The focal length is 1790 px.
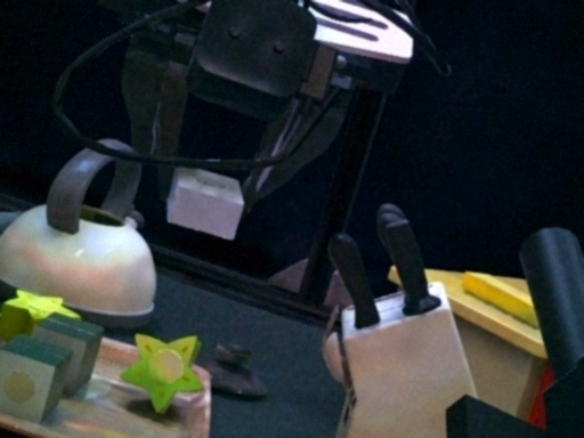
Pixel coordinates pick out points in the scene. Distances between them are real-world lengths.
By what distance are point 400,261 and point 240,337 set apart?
37.3 centimetres

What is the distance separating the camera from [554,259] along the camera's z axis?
67.4 cm

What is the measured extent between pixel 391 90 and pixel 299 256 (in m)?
0.636

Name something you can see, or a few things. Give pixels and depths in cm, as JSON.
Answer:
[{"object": "toy knife", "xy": [364, 318], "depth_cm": 102.9}, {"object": "black utensil", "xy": [400, 229], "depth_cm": 101.8}, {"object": "green toy", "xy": [171, 365], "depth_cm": 110.9}, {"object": "white block", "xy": [210, 212], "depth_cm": 96.4}, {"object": "yellow block", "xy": [518, 298], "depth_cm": 118.2}]

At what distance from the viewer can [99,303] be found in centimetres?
127.1

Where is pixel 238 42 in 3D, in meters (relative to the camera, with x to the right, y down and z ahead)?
(-0.023, -0.075, 0.765)

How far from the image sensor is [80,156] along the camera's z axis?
128.2 centimetres

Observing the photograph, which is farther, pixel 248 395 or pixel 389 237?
pixel 248 395

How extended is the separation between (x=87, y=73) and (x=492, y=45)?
0.342m

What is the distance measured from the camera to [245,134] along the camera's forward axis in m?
1.489

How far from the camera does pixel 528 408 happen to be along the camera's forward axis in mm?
1159

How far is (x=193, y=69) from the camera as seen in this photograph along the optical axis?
2.505 feet

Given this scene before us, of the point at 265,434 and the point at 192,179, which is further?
the point at 265,434

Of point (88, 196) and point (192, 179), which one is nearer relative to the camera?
point (192, 179)

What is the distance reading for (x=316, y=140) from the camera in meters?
0.881

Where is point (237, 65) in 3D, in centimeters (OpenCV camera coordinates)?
(-2.3, -6.5, 76.0)

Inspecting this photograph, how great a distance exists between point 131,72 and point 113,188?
1.629ft

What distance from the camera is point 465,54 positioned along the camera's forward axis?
1443mm
